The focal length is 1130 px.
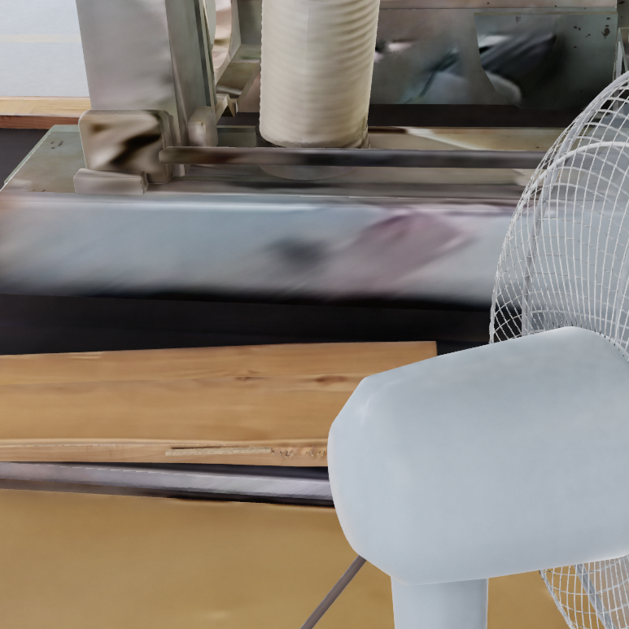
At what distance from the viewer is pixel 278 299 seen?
122.6 cm

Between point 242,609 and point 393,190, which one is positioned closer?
point 242,609

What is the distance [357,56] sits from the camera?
1.15 m

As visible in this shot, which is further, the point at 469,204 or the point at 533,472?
the point at 469,204

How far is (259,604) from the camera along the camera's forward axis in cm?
94.3

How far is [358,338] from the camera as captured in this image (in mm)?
1238

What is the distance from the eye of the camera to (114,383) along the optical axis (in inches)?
45.63

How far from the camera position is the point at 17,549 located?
101.5 cm

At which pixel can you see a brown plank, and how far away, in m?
(286, 408), 1.106 m

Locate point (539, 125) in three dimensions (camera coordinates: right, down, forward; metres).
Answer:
(0.335, -0.281, 1.677)

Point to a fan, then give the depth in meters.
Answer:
[610,450], 0.471 meters

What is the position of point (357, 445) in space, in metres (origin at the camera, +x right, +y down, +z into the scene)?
(0.018, 0.055, 0.474)

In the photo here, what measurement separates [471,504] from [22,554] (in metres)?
0.65

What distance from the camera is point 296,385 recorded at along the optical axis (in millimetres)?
1137

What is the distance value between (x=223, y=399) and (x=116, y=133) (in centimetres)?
31.7

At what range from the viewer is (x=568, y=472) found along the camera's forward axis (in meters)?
0.47

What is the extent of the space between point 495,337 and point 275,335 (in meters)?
0.24

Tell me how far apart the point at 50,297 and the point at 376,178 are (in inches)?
16.62

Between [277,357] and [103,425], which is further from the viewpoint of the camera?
[277,357]
